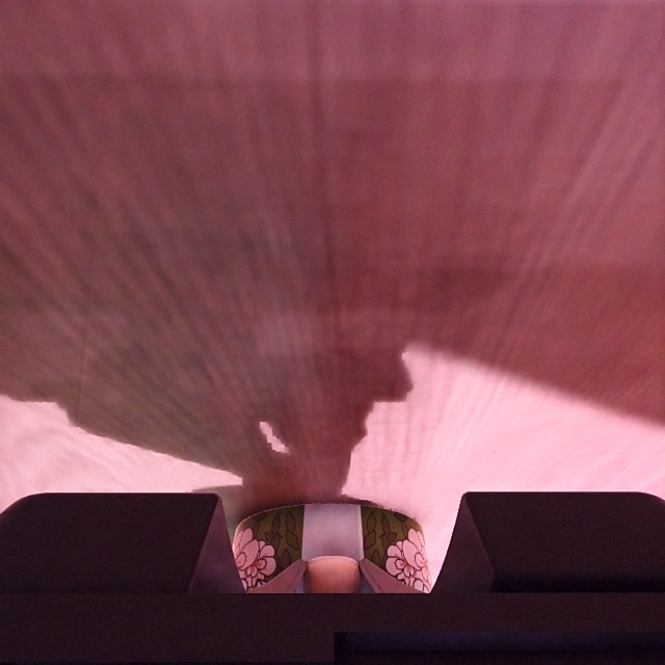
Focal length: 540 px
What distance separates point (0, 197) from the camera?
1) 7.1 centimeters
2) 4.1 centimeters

1

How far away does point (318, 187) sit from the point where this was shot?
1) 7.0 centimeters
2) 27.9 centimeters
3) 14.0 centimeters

1

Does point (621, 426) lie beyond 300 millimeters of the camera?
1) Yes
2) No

2

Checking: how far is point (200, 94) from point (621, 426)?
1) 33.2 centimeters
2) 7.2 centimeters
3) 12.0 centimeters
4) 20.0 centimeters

3

